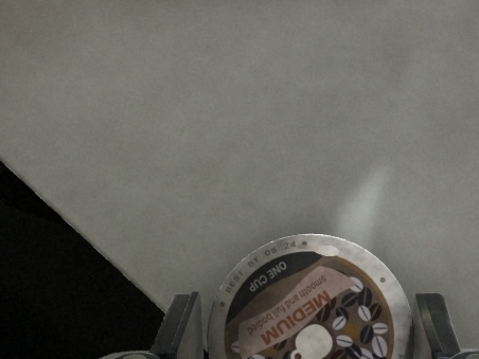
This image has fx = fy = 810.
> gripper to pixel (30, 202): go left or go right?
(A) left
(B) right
A
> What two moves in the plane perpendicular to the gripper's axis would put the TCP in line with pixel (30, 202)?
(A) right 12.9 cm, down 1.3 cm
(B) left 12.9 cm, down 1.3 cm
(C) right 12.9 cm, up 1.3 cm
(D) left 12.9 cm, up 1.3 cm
B
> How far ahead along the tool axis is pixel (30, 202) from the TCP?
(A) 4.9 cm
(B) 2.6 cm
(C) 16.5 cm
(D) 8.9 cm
C
